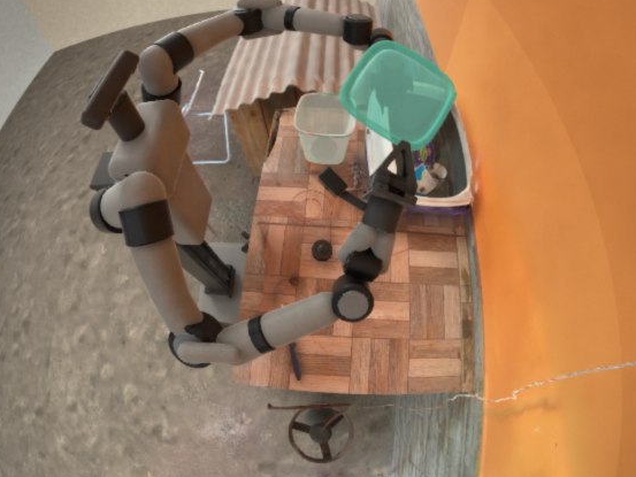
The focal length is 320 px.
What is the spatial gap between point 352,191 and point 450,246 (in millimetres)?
333

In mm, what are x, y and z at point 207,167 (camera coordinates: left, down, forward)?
(775, -501, 2139)

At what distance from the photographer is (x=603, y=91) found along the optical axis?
31.9 cm

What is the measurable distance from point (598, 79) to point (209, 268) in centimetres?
132.1

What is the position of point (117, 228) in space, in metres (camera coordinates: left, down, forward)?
(0.379, -0.020, 0.531)

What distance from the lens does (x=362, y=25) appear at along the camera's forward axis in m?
0.56

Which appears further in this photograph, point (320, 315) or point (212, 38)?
point (212, 38)

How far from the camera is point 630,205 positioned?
0.29m

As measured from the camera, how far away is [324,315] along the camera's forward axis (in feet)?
1.57

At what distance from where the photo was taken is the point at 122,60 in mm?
441

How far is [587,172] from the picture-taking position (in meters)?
0.38

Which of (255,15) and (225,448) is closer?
(255,15)

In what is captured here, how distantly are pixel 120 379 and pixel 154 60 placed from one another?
1836 millimetres

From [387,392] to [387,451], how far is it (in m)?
1.02

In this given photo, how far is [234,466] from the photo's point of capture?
4.576 ft

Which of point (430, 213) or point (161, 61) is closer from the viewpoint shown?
point (161, 61)

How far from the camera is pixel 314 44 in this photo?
4.287ft

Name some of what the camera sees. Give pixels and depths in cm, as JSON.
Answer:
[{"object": "green container lid", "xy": [403, 77], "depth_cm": 47.5}, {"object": "translucent food container", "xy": [313, 115], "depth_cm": 96.6}]
